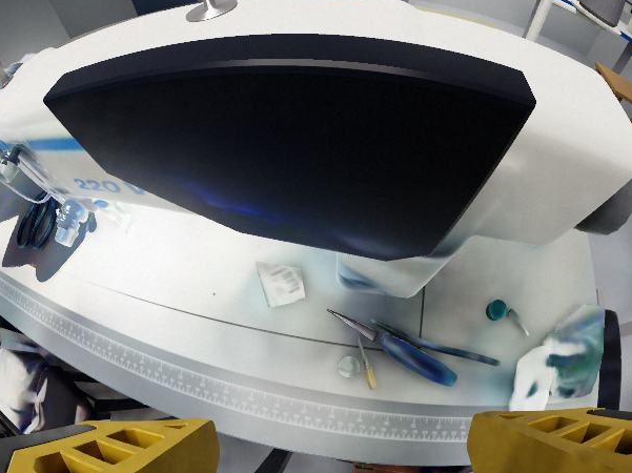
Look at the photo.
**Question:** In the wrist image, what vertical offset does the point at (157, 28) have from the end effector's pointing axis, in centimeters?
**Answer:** 14.9 up

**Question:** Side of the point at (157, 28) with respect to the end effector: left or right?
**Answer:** left

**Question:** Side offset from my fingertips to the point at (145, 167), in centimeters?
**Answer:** 7.9 to the left

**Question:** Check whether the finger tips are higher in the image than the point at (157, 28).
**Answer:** no

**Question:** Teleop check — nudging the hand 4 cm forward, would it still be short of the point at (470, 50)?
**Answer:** no

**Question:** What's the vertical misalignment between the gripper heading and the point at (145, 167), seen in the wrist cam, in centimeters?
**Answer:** 8.3 up

